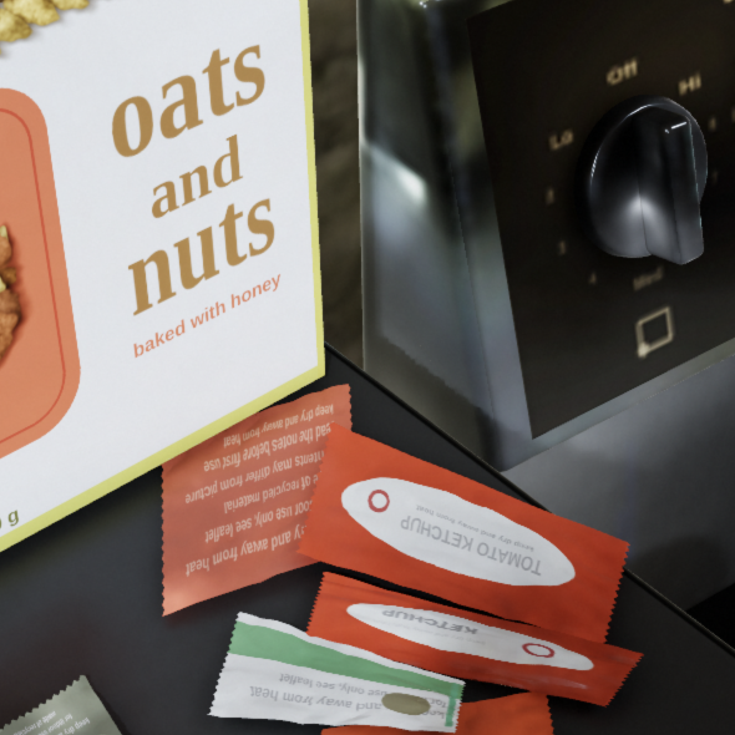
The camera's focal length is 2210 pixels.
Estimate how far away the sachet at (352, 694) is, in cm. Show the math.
True span: about 5.3 cm
Edge pixels: (224, 663), (455, 719)
Span in pixels = sqrt((455 - 224)^2 + (719 - 663)^2) = 238 px
Depth = focal length * true span / span in pixels = 2210 * 5.3 / 238 = 49.2 cm
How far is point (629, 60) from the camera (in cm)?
62.9
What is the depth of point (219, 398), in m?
0.525
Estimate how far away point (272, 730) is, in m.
0.468
